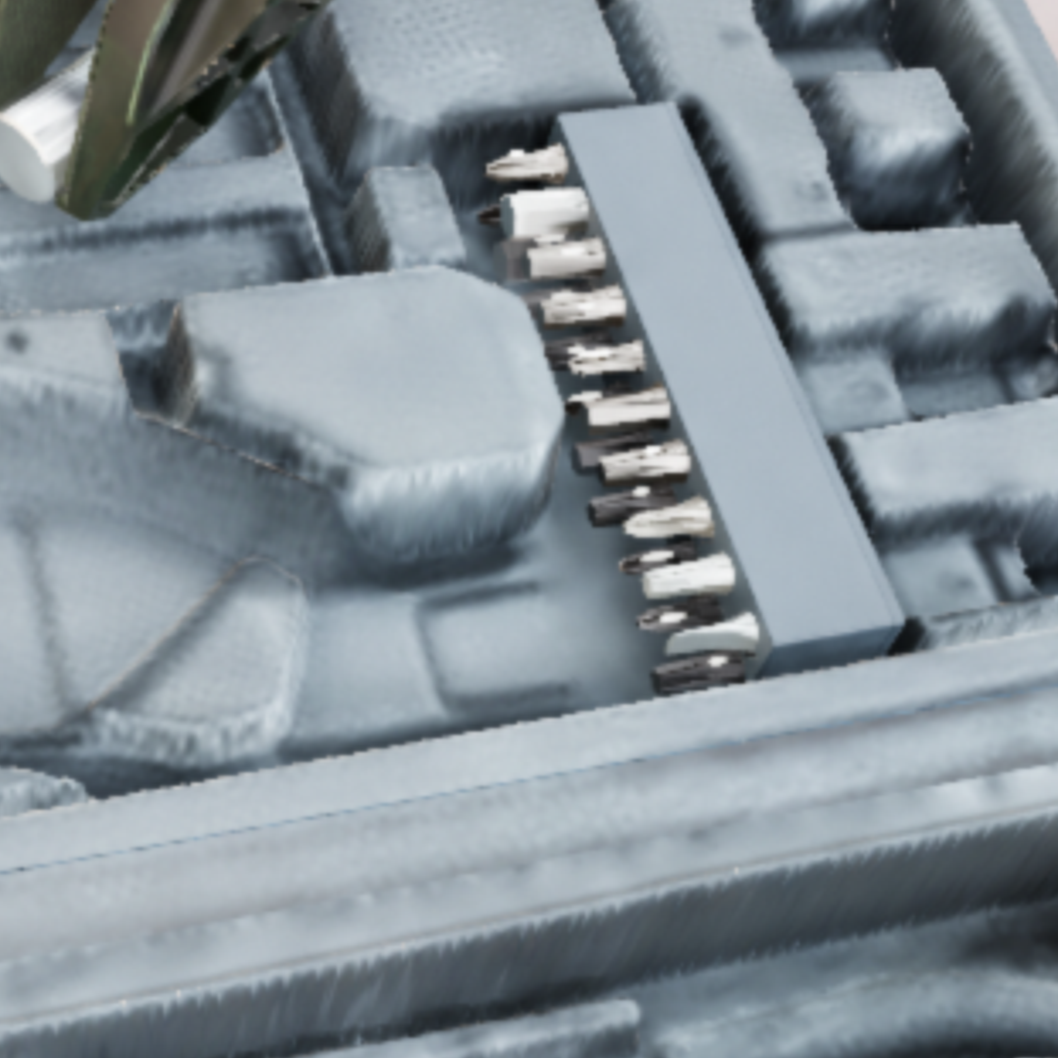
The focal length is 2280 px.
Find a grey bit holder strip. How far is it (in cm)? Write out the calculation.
Pixel: (797, 586)
Endpoints: (618, 432), (785, 357)
Span in pixels = sqrt((785 - 618)^2 + (432 - 357)^2) = 183 px
True span ≈ 2.3 cm
Distance = focal length * true span / span in pixels = 2280 * 2.3 / 183 = 28.7 cm
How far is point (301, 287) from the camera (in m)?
0.280
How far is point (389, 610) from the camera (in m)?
0.275
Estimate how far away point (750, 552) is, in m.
0.265
